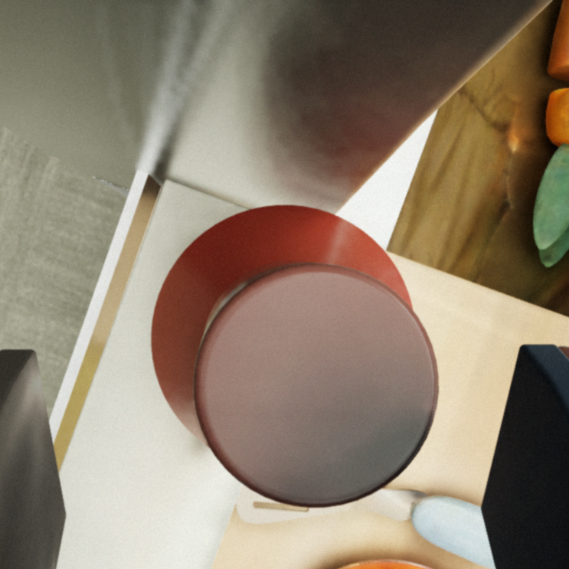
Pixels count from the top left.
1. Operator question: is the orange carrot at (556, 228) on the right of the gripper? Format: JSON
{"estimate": true}
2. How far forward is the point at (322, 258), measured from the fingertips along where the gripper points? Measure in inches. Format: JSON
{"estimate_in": 0.7}
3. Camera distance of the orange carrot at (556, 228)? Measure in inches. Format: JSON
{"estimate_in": 15.9}
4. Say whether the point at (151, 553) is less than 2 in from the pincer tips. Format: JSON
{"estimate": false}
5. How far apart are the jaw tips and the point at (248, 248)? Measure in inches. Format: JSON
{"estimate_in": 0.9}
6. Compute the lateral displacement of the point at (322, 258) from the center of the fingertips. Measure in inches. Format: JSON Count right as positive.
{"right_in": 0.2}
